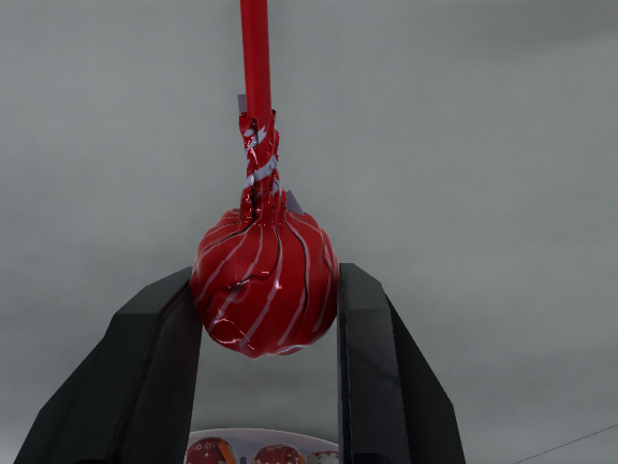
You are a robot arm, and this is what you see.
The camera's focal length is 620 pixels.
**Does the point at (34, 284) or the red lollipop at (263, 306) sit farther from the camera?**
the point at (34, 284)

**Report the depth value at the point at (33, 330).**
approximately 23.6 centimeters

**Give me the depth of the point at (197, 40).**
approximately 13.0 centimeters

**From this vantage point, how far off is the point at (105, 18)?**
approximately 12.7 centimeters

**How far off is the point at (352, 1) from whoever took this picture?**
approximately 12.0 centimeters

